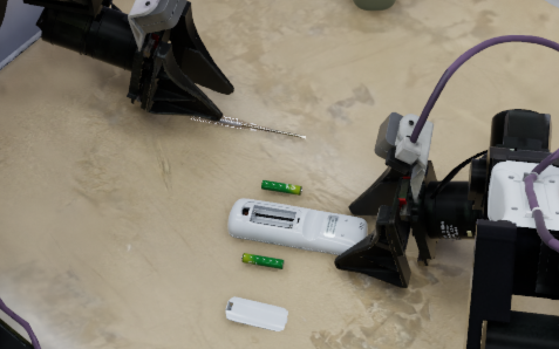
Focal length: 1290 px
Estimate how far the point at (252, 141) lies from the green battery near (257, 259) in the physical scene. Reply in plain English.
Close to 0.16 m.
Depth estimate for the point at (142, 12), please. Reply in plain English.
It's 1.27 m away.
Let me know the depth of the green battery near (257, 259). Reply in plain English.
Around 1.32 m.
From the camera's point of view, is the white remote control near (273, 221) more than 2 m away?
No.
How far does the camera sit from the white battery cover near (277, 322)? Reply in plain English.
It's 1.29 m away.
